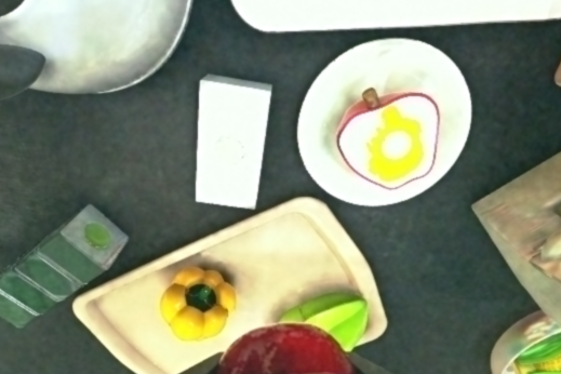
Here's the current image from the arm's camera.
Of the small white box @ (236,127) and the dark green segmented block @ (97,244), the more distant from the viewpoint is the dark green segmented block.
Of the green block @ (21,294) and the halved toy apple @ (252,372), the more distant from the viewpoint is the green block.
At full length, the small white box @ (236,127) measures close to 7 cm.
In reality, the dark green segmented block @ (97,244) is 4 cm wide.
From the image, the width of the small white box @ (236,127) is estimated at 4 cm.
